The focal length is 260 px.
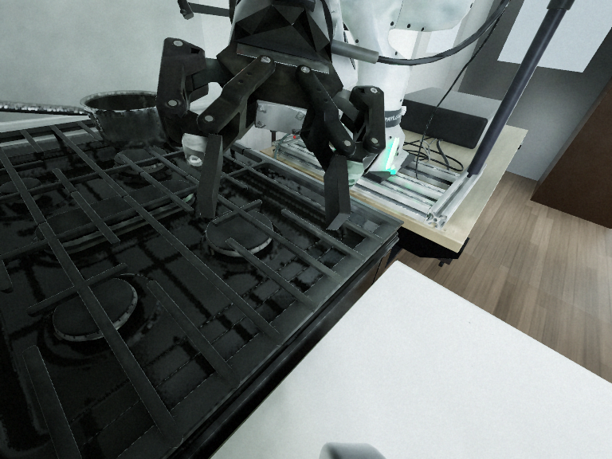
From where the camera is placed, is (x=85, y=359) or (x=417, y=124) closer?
(x=85, y=359)

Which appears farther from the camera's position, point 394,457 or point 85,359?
point 85,359

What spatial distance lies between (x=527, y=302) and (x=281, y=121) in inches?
76.57

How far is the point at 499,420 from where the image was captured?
0.238 m

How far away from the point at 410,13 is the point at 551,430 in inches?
24.17

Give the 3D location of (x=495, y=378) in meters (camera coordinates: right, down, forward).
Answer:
(0.193, 0.152, 0.268)

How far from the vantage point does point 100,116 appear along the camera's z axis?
48.2 cm

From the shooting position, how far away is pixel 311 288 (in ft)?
0.984

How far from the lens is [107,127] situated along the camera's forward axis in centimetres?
49.5

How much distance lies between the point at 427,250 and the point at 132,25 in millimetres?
939

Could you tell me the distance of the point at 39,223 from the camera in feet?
1.129

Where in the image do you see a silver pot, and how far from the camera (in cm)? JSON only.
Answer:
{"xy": [127, 127], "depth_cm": 49.7}

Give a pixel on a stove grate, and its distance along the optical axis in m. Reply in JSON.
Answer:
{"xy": [71, 127], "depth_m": 0.609}

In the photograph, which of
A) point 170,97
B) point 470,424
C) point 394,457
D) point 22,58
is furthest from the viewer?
point 22,58

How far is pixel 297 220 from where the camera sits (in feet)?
1.288

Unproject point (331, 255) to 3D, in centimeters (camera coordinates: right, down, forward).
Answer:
(3.8, 3.8, 38.7)

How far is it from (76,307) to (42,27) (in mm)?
690

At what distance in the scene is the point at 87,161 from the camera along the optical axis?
482 mm

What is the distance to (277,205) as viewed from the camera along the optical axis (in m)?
0.497
